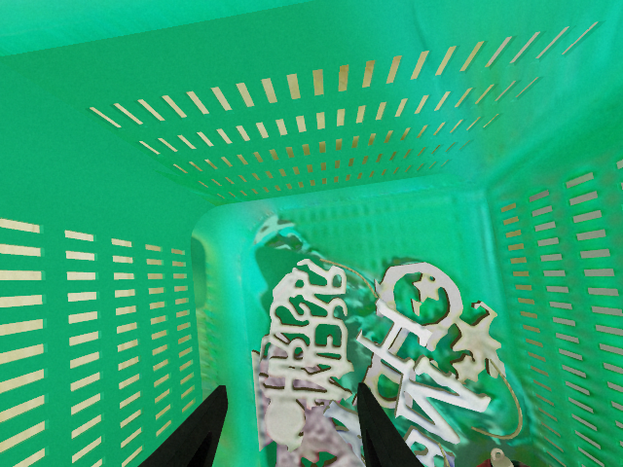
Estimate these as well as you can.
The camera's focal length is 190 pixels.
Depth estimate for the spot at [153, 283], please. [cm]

10.5 cm.

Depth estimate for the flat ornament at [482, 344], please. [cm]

11.7 cm.

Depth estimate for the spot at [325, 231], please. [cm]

12.9 cm.

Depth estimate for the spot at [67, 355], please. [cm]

7.2 cm.

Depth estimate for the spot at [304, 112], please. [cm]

7.2 cm.

